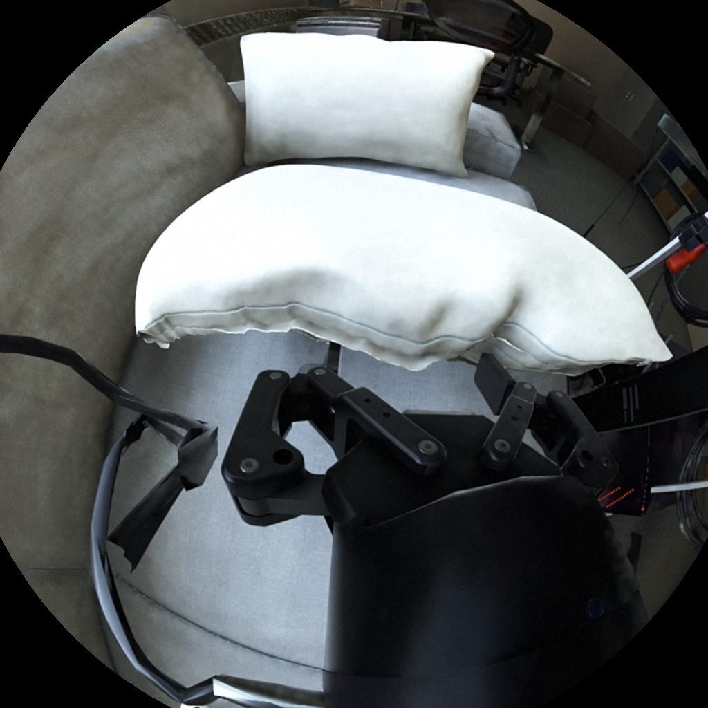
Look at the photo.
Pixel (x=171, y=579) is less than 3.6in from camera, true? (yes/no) No.
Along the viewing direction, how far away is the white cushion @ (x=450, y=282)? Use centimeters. 11.7cm.
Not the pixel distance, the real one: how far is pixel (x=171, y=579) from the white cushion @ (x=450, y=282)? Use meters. 0.429m.
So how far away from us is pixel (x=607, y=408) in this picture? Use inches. 12.7in.
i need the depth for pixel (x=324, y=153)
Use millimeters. 392mm.
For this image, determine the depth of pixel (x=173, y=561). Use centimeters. 21.5cm.
